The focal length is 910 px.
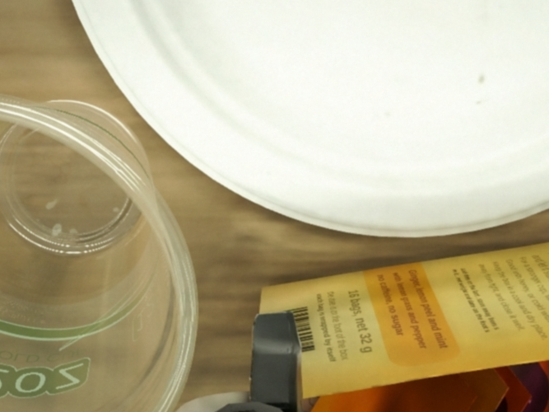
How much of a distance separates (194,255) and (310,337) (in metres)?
0.062

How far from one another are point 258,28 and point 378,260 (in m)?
0.090

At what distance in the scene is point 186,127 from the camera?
277 millimetres

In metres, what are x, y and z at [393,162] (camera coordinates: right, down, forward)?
(0.038, -0.014, 0.291)

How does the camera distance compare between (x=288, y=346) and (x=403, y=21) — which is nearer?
(x=288, y=346)

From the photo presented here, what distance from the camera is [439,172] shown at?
0.952 ft

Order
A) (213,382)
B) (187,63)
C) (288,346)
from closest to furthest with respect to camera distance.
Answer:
(288,346) < (187,63) < (213,382)

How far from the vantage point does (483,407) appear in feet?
0.859

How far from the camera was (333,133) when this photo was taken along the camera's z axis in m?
0.294

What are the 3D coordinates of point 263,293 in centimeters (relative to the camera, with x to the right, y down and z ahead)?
(-0.4, 3.0, 31.0)

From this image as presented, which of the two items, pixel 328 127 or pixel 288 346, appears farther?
pixel 328 127

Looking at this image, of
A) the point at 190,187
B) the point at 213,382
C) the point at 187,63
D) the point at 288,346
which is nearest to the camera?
the point at 288,346

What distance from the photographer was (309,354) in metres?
0.261

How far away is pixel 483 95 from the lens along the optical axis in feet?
0.975

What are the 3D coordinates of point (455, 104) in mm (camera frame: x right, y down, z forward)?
(59, -33, 298)

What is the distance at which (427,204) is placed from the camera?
0.942 ft

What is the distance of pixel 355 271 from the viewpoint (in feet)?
1.040

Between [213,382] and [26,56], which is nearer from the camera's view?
[26,56]

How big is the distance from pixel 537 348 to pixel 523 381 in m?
0.030

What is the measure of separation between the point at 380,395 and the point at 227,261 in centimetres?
6.9

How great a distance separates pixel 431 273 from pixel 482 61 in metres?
0.071

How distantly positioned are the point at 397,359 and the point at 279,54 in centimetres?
10.5

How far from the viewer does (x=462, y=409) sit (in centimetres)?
26.3
